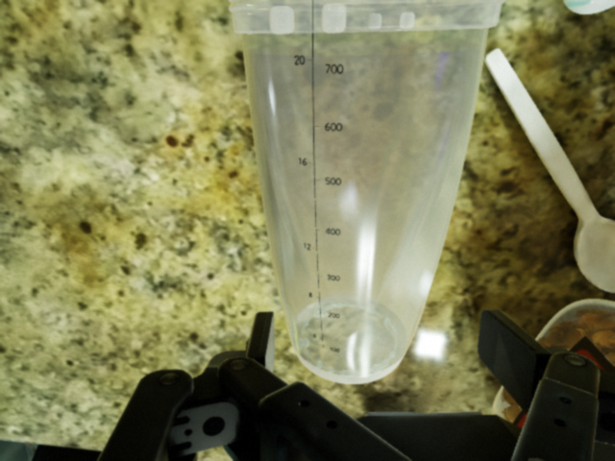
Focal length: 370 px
Input: Camera-to-point x=323, y=347 range? (Unit: cm) Return JSON.
Output: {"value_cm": 17.9}
Input: In this picture, how far from the camera is the clear cup @ x=394, y=112? (Unit: cm) Return JSON.
Output: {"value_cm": 11.9}
Input: How far is the clear cup @ x=394, y=112 from the white spoon @ x=591, y=224? (Unit: cm) Return JSON.
Output: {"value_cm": 17.7}
Input: Quick one: point x=473, y=192 or point x=229, y=327, which is farther out from the camera? Return JSON.
Output: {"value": "point x=229, y=327"}
Input: Report the depth value at the white spoon @ x=591, y=224. (Unit: cm) Return JSON.
Output: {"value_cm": 22.1}
Input: How far is point x=443, y=365 from where the picture was taken? (Unit: cm) Return JSON.
Output: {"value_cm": 28.1}
Input: What's the as-the-crow-flies distance from point x=323, y=347 to point x=443, y=365? (Unit: cm) Return JSON.
Output: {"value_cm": 14.5}
Input: distance from camera to point x=584, y=99? (Unit: cm) Return JSON.
Output: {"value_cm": 19.9}
